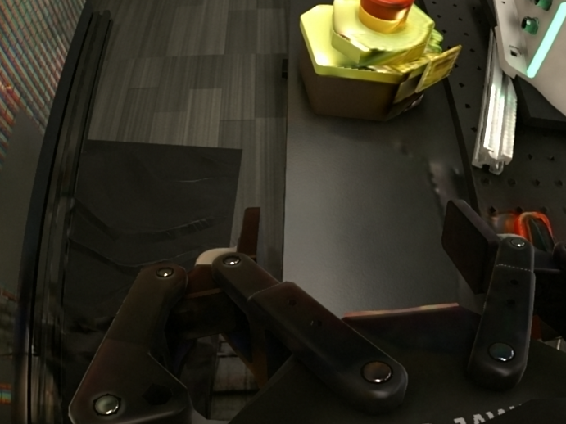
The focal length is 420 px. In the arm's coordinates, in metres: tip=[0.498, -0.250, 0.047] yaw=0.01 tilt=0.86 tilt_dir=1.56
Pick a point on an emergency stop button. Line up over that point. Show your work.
Emergency stop button: at (387, 44)
Where the gripper would land: (321, 287)
Gap right in the image ≈ 0.051 m
Gap up in the image ≈ 0.152 m
Image right, in the arm's axes = (cos(yaw), sin(yaw)) = (cos(0.01), sin(0.01)) = (1.000, 0.010)
Image up, in the arm's axes = (-sin(yaw), cos(yaw)) = (-0.010, 1.000)
Move = gap right × image right + gap up × image up = 0.051 × (1.000, 0.010) + 0.152 × (-0.010, 1.000) = (0.049, 0.153) m
Target = tip + move = (0.498, -0.250) + (0.049, 0.153) = (0.547, -0.097) m
Length of the move = √(0.049² + 0.153²) = 0.161 m
Already lined up (within 0.02 m)? 0.161 ≥ 0.02, so no
